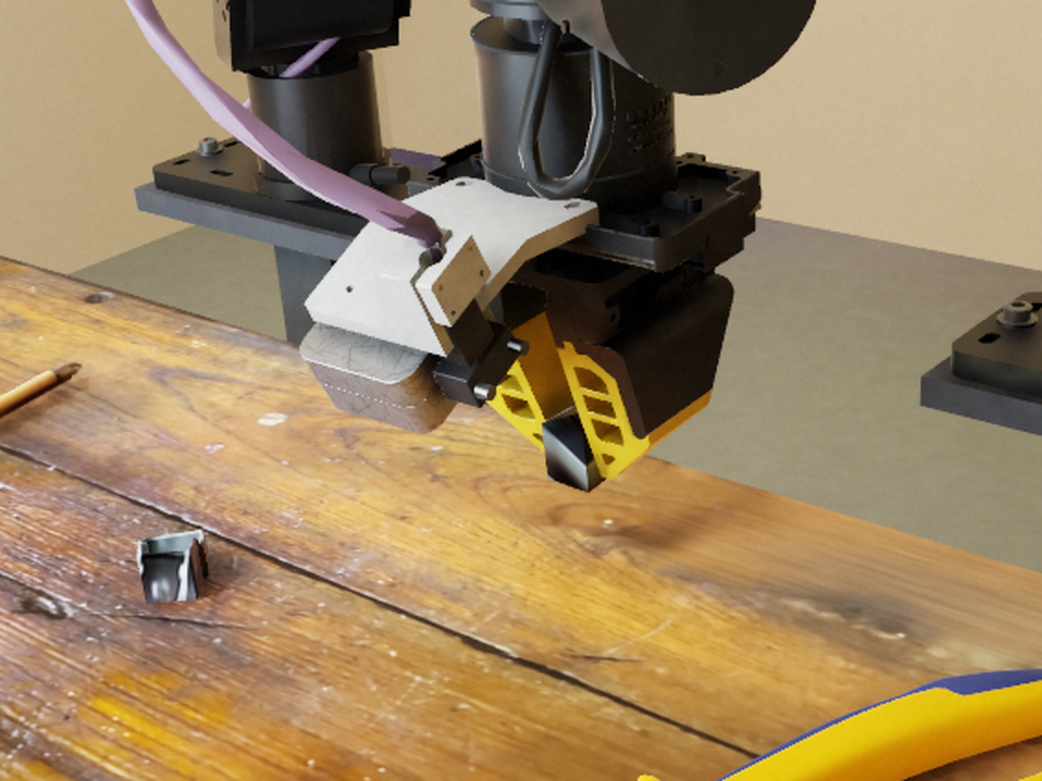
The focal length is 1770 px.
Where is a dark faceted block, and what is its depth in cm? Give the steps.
Location: (579, 462)
Endpoints: (551, 417), (581, 490)
Span in the image = √((581 - 551)² + (490 - 417)²) = 79 px
Real span ≈ 2.6 cm
Depth = focal length × real span / span in the image = 1770 × 2.6 / 79 = 58.3 cm
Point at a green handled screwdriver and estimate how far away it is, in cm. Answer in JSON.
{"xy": [52, 381], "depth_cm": 70.6}
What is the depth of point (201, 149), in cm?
93.5
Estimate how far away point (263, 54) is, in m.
0.830
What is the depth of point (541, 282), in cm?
51.0
